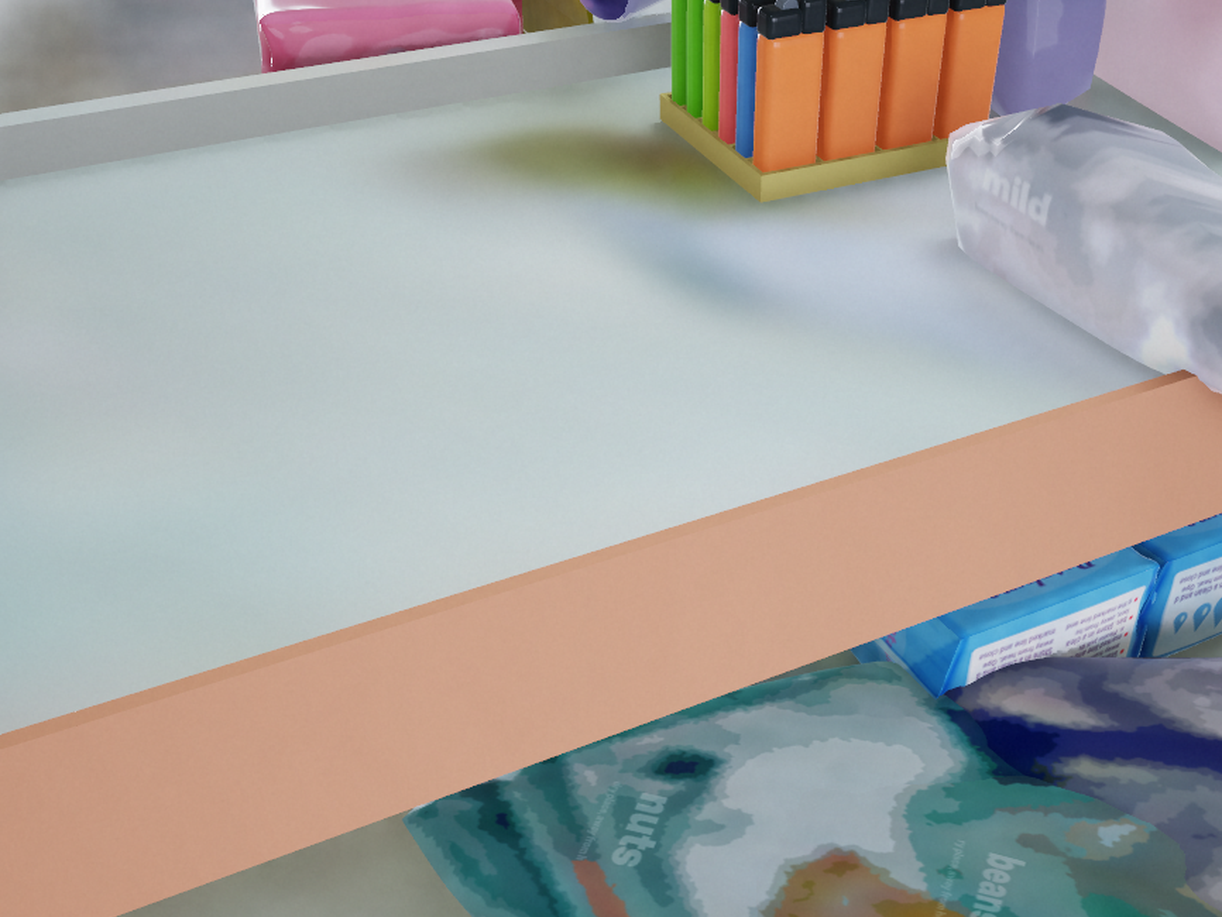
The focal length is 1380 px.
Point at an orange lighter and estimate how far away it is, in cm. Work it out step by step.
Location: (795, 31)
Edge pixels: (756, 78), (820, 82)
Span in the image = sqrt((820 - 756)^2 + (82 - 78)^2) = 64 px
Physical span ≈ 2.1 cm
Depth = focal length * physical span / span in the image = 1380 * 2.1 / 64 = 45.3 cm
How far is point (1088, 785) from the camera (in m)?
0.671
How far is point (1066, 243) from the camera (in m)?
0.385
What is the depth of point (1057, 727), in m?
0.698
